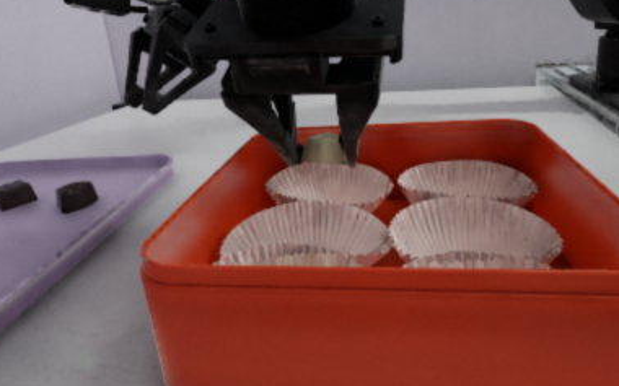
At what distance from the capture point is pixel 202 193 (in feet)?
0.77

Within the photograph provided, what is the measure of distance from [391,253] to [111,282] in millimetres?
161

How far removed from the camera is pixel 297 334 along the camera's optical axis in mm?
161

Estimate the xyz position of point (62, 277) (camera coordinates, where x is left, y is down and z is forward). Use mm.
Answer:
(147, 49, 280)

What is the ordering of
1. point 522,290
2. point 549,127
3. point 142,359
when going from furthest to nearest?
1. point 549,127
2. point 142,359
3. point 522,290

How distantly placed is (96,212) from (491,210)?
287 millimetres

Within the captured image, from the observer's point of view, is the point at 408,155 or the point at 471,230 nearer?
the point at 471,230

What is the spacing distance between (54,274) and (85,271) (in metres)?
0.02

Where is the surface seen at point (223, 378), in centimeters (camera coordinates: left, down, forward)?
(3.1, 6.6, 17.4)

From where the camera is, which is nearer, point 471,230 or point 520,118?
point 471,230

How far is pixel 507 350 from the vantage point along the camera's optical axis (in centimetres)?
14.9

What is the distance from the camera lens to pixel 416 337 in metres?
0.15

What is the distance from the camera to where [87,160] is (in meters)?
0.46

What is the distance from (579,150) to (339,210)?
25.6 cm

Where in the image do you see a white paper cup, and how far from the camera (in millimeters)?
(469, 175), 313 millimeters

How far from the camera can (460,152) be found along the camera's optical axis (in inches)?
12.24

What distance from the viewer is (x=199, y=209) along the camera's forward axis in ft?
0.77

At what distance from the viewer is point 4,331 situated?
0.24 m
